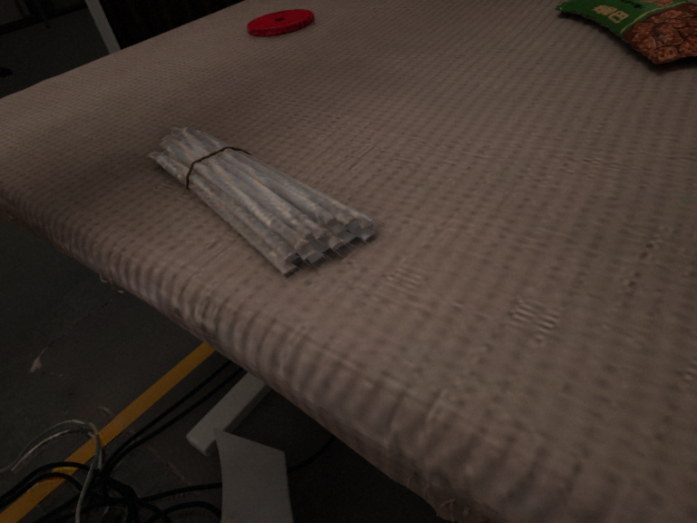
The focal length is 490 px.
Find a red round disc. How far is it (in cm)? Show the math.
Position in the image: (271, 25)
Edges: (247, 30), (313, 15)
Apparent span = √((313 - 247)² + (30 - 15)²) = 68 px
Real span ≈ 9.7 cm
Distance = focal length · real span / apparent span = 490 · 9.7 / 68 = 69.9 cm
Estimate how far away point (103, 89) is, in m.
0.60
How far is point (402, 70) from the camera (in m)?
0.50
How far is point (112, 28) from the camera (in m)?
1.01
